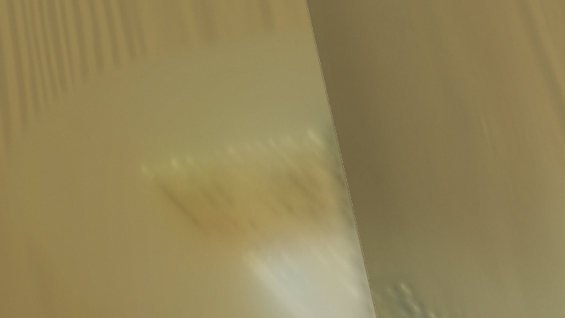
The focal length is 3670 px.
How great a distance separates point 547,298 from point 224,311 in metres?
0.201

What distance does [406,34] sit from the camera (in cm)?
142.1

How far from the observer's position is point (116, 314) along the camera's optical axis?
1160 mm

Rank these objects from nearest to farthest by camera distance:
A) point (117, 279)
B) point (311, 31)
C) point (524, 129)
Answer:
1. point (117, 279)
2. point (311, 31)
3. point (524, 129)

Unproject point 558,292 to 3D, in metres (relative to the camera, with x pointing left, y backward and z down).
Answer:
(-0.100, -1.327, 0.048)

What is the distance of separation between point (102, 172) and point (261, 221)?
0.057 metres

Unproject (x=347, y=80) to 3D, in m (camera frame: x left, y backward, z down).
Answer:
(-0.025, -1.405, -0.030)

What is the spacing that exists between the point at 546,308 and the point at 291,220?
6.64 inches

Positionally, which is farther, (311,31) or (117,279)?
(311,31)

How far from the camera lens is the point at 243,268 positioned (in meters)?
1.171

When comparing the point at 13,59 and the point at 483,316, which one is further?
the point at 483,316

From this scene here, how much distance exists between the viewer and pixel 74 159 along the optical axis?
1207mm

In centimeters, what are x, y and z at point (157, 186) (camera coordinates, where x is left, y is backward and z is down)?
(4.1, -119.7, 0.9)

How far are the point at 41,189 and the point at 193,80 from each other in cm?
6.9

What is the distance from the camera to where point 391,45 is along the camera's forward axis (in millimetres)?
1417

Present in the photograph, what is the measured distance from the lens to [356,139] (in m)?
1.383

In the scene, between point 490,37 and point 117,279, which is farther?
point 490,37

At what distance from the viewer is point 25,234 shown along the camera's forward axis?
1.184 m

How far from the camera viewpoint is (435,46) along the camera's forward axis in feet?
4.645

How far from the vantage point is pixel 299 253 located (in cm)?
117.5

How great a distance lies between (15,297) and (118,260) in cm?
3.5

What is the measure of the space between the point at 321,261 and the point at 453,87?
24.2cm

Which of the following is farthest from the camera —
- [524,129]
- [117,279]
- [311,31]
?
[524,129]
